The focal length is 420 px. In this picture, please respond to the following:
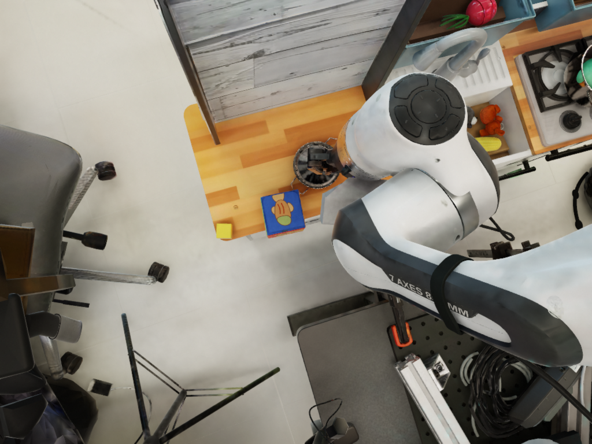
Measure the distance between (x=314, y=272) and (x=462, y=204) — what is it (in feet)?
3.496

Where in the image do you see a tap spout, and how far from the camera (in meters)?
[428, 54], 0.755 meters

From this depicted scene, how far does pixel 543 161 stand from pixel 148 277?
4.752 feet

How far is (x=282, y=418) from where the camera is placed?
139.9 centimetres

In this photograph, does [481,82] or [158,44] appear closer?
[481,82]

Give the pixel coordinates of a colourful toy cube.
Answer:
[281, 213]

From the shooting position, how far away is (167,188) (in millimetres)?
1435

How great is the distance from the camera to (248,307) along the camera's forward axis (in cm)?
142.1

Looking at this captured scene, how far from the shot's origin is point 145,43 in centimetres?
147.2

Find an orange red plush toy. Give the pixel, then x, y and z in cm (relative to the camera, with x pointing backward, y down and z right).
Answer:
(485,115), at (-99.0, -25.1, 44.8)

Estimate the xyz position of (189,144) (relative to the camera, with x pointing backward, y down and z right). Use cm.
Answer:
(-145.3, -26.8, -37.0)

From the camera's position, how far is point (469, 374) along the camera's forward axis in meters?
0.732

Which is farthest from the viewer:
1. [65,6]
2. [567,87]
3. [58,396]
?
[65,6]

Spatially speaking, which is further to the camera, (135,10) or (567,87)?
(135,10)

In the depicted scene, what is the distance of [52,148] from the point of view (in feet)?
3.054

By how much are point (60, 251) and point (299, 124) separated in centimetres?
61.2

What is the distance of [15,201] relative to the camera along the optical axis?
91.1cm

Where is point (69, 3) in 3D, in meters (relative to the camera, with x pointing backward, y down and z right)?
(-1.464, -0.765, -0.791)

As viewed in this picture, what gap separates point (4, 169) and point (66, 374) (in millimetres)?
765

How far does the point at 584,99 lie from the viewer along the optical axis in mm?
882
